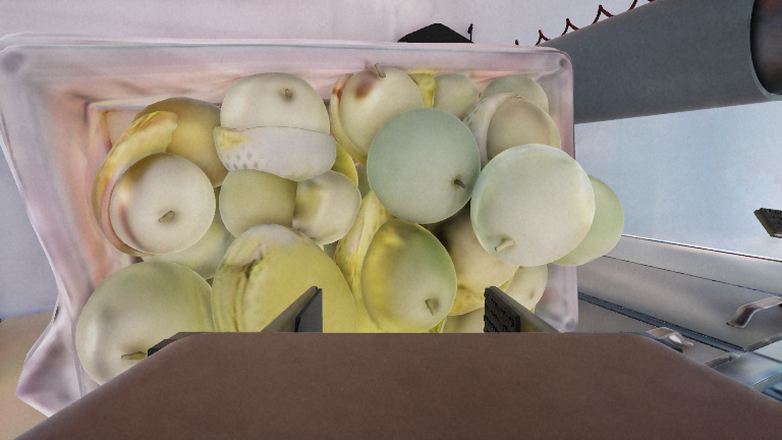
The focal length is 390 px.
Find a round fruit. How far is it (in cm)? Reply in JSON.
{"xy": [352, 104], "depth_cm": 33.8}
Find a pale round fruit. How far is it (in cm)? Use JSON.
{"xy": [536, 189], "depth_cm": 27.6}
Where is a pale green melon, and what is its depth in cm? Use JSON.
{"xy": [432, 162], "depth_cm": 29.9}
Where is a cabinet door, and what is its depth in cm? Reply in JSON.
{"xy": [770, 279], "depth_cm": 98.3}
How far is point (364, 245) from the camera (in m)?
0.319
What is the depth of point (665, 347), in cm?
9.0
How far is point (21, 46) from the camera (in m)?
0.244
